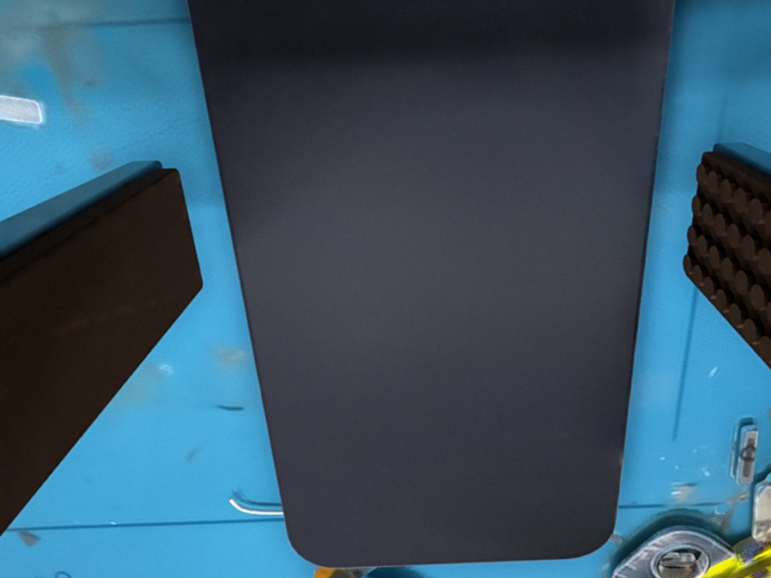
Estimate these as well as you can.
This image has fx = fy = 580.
wrist-cam gripper alignment to the spot at <739, 62> - right by 52mm, then up by 22mm
in-plane offset from the gripper's centerline to the whitish flat strip @ <22, 109> - left by 73mm, then up by 14mm
camera range to the spot at <739, 62> - 100mm
fingertips to the whitish flat strip @ <22, 109> along approach axis - 6mm
the spot at <706, 70> above/below tool axis (wrist cam) - up by 20mm
the spot at <145, 17> depth (from camera) - 97mm
